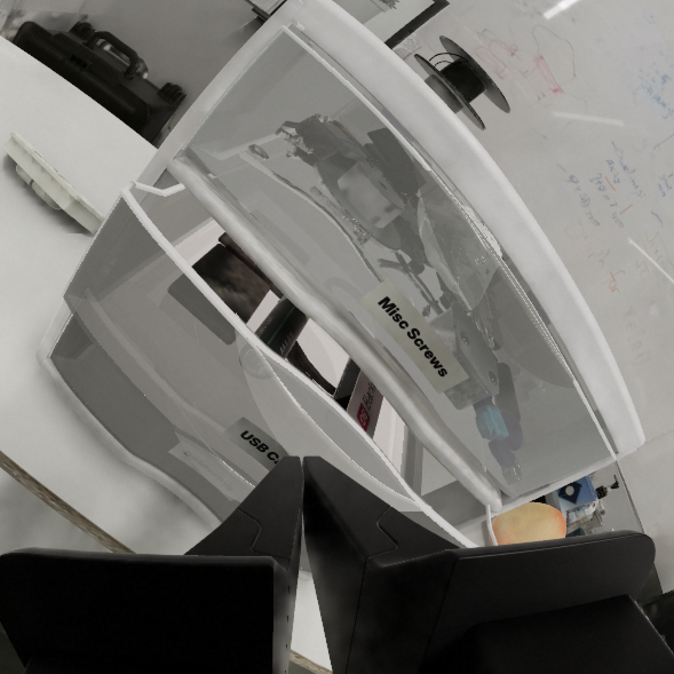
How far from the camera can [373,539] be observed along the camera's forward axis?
61 millimetres

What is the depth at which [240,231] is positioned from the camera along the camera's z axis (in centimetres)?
12.1

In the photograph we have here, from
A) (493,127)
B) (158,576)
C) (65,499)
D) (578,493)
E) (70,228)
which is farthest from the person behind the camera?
(493,127)

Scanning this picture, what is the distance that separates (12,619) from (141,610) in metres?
0.02

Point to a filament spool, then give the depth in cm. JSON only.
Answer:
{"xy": [462, 72], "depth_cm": 76.5}

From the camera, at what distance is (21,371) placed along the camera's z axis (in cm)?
15.7

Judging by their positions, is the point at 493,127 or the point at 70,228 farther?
the point at 493,127

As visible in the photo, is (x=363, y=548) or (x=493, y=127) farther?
(x=493, y=127)

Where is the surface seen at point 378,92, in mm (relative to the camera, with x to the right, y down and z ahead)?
(11, -58, 98)

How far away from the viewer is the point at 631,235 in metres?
1.05

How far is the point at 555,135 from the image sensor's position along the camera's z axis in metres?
0.99

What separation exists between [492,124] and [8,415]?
1.15m

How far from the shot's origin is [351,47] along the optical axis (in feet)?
0.31

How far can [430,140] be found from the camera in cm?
10.0

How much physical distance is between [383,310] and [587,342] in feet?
0.19

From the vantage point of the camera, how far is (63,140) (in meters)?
0.27

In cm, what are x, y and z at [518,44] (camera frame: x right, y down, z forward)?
(45.5, -72.1, 89.8)
